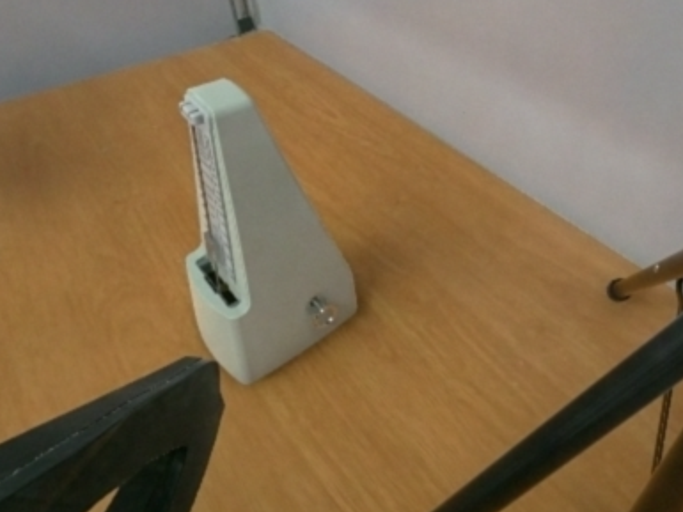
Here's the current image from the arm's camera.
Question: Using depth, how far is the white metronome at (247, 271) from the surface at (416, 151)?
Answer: roughly 0.305m

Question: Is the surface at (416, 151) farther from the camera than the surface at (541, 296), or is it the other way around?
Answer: the surface at (416, 151)

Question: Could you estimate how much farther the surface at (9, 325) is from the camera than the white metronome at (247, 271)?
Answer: roughly 0.127m

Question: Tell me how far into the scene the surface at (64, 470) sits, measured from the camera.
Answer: roughly 0.070m

